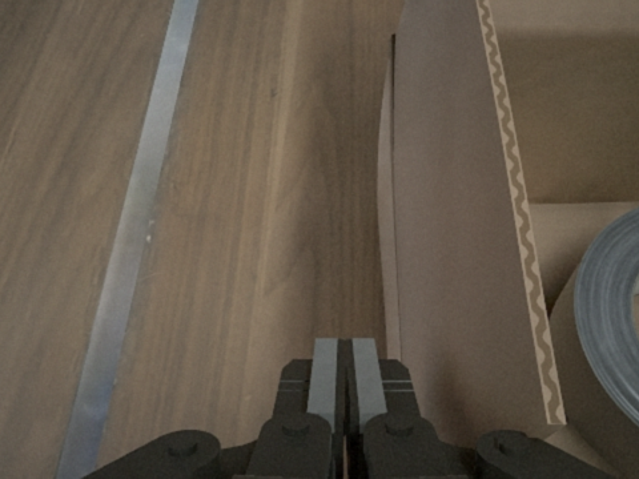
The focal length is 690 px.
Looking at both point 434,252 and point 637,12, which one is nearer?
point 434,252

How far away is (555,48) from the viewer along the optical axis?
0.30 m

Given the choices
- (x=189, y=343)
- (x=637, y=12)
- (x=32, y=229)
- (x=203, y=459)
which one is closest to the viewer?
(x=203, y=459)

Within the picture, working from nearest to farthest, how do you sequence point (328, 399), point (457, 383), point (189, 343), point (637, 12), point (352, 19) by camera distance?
point (328, 399) → point (457, 383) → point (637, 12) → point (189, 343) → point (352, 19)

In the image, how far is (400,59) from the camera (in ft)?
0.91

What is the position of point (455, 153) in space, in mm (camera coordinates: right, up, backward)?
(33, 21, -166)

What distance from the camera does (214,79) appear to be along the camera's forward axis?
47.0 centimetres

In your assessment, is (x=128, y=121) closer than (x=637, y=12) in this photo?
No

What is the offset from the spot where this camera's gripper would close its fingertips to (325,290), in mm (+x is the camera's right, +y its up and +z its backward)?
(-2, 5, -230)

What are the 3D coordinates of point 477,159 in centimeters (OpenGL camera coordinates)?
(3.4, 1.7, -14.9)

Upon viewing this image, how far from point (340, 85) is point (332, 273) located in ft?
0.47

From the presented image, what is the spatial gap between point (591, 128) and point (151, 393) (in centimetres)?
26.2

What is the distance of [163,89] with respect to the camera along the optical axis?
1.530 feet

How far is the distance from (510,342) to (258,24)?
419 millimetres

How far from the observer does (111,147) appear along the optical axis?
1.452ft

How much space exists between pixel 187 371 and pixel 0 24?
30.9 centimetres

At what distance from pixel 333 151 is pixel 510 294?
1.046ft

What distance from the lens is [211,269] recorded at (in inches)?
15.54

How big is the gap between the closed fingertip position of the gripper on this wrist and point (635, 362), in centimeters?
19.1

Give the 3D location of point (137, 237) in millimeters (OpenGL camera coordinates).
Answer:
(-106, 1, -407)

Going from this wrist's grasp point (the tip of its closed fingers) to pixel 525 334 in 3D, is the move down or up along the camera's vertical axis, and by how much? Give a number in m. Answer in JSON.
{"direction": "up", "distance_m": 0.018}

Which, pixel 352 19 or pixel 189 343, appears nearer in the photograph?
pixel 189 343

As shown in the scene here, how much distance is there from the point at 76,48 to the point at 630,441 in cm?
42.4

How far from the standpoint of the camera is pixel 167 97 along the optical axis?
46.3 cm

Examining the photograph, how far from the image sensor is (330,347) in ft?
0.50

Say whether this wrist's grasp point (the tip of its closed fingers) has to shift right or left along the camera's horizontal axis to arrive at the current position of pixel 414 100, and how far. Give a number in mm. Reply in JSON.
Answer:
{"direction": "right", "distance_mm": 26}

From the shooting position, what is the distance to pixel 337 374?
0.456ft
